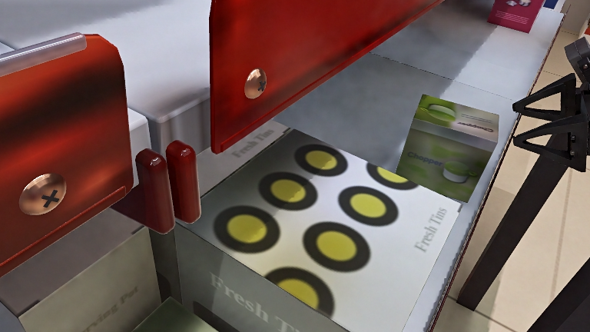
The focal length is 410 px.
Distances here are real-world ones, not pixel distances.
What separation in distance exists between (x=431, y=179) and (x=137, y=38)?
53.2 centimetres

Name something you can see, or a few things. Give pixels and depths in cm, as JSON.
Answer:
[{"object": "chopper carton", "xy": [459, 157], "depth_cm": 57.0}]

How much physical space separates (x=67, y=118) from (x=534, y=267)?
66.57 inches

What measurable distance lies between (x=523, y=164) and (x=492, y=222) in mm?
522

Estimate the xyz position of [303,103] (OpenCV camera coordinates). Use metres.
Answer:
(0.017, -0.119, 0.786)

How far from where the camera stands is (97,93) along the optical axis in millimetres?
86

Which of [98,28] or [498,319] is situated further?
[498,319]

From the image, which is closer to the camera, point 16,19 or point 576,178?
point 16,19

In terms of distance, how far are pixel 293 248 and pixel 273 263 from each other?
0.015 meters

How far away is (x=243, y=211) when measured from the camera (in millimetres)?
236

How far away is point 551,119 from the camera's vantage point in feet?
1.900

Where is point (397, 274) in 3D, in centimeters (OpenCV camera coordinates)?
(5.3, 5.6, 21.2)

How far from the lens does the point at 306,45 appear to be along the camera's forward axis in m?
0.153

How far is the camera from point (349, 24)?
0.586ft

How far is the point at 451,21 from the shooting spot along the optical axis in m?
1.280

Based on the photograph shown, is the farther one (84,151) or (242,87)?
(242,87)

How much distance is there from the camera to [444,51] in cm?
107.1

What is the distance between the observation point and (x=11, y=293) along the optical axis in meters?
0.189
